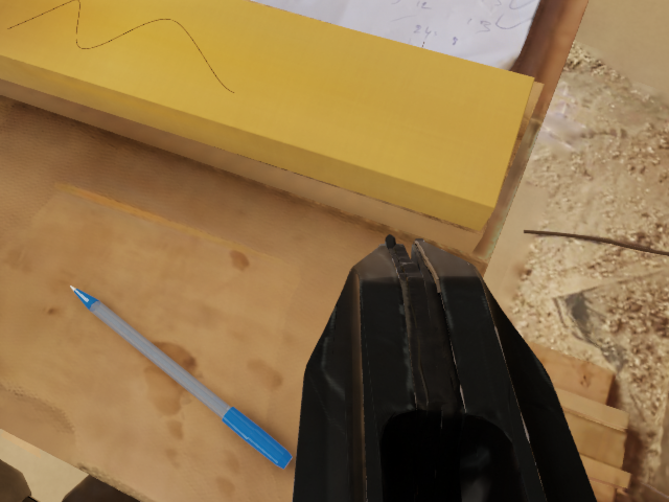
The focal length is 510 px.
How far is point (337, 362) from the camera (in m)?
0.073
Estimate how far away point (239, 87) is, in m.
0.240
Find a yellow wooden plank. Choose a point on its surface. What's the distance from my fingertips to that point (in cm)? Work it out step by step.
Where the fingertips would meet: at (402, 249), depth ~ 10.9 cm
Yellow wooden plank: at (420, 131), depth ~ 22.7 cm
Ahead = object depth - fingertip depth = 22.7 - 10.9 = 11.8 cm
Right of the fingertips ~ 2.4 cm
Down from the fingertips ~ -5.3 cm
Total distance = sqrt(ahead**2 + right**2 + down**2) = sqrt(11.8**2 + 2.4**2 + (-5.3)**2) = 13.2 cm
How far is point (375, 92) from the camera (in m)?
0.234
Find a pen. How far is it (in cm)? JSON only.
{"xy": [121, 329], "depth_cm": 26.3}
